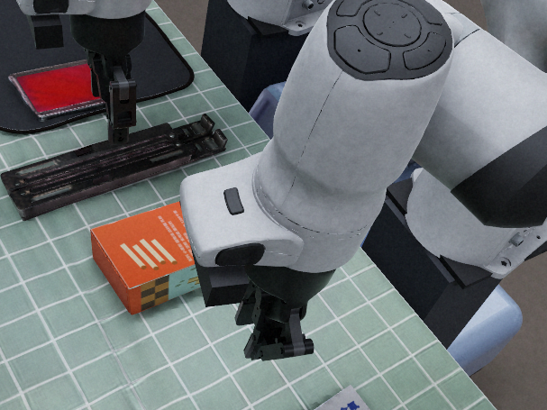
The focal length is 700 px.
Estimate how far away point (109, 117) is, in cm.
74.7
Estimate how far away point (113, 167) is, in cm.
82.4
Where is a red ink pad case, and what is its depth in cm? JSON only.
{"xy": [48, 93], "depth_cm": 87.8}
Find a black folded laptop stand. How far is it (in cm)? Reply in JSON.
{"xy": [76, 185], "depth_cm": 79.3}
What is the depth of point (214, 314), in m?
0.745
